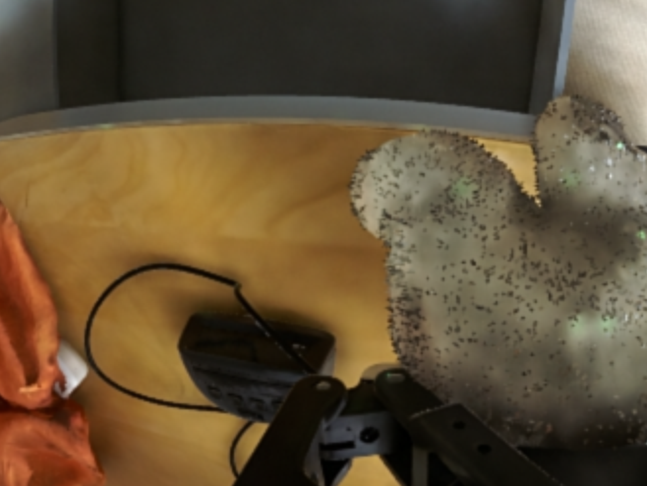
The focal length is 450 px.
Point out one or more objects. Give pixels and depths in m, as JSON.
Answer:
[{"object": "teddy bear", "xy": [484, 305], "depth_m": 0.088}]

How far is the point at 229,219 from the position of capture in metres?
0.27

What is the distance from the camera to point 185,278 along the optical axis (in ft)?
0.96

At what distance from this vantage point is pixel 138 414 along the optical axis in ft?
1.24

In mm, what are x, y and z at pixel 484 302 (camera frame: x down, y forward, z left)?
(12, 89, -33)

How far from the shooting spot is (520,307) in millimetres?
85

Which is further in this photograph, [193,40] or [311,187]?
[193,40]

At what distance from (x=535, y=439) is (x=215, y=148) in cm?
22.2

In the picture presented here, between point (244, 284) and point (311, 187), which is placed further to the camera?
point (244, 284)

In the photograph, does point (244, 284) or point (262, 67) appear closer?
point (244, 284)

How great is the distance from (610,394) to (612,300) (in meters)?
0.02

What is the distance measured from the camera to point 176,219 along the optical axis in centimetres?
27.7

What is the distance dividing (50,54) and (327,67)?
528 millimetres

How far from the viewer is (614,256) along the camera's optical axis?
93 mm

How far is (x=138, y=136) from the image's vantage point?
0.860 ft

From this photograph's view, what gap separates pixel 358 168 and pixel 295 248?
0.13 m

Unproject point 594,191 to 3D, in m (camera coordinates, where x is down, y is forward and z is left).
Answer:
(-0.014, 0.097, -0.066)

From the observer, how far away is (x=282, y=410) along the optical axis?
0.10 meters
